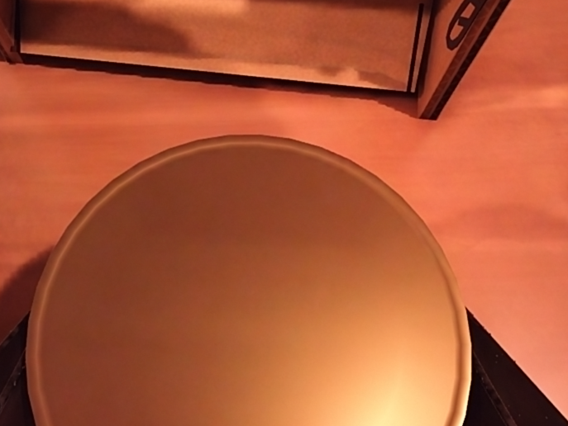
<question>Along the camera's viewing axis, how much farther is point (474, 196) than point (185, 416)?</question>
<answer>roughly 12.7cm</answer>
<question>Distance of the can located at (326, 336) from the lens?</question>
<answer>roughly 10.6cm</answer>
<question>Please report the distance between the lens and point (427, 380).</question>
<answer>roughly 10.5cm</answer>
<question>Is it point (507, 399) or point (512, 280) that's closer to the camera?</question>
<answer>point (507, 399)</answer>
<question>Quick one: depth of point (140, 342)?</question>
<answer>roughly 10.3cm</answer>
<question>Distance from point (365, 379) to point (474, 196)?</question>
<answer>roughly 13.6cm</answer>
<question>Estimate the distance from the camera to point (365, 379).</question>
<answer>roughly 10.4cm</answer>
